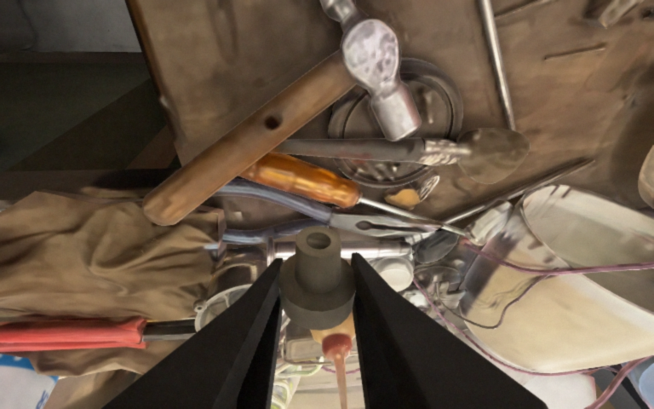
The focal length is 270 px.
The red handled pliers at (13, 330) appears at a camera distance of 8.3 in.
From the lens, the dark grey stepped cylinder at (325, 278) is about 3.6 in away.
Comparing the wooden handled hammer at (359, 60) and the long pink wire at (593, 268), the more distant object is the long pink wire.
The long pink wire at (593, 268) and the dark grey stepped cylinder at (325, 278) sit about 6.8 in from each other.
The utensil at (472, 150) appears at a camera distance of 6.8 in.
In camera coordinates, the spot at pixel (214, 260) has a depth of 8.4 in.
